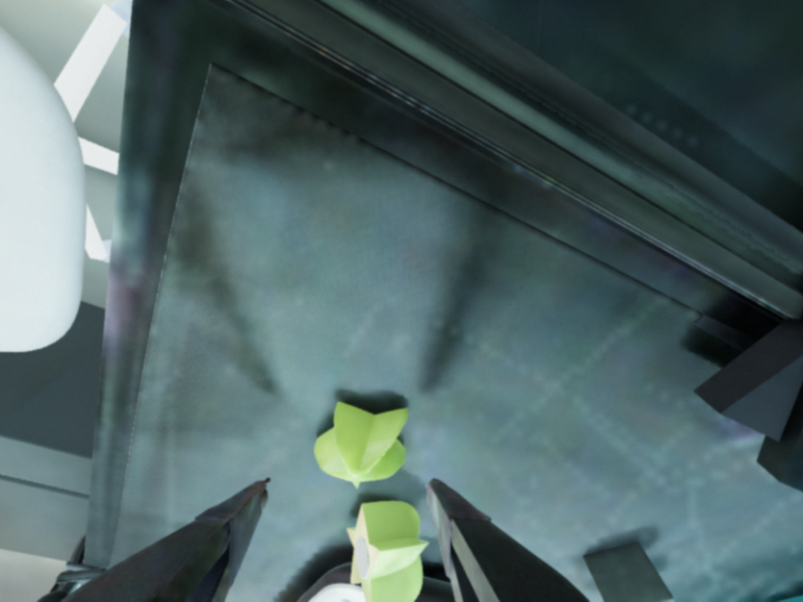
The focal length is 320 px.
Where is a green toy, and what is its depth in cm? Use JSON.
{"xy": [379, 523], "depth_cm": 17.4}
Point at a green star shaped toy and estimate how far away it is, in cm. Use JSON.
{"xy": [377, 452], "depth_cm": 13.7}
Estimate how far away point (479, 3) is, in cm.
8.4
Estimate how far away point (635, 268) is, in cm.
11.9
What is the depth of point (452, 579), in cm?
10.5
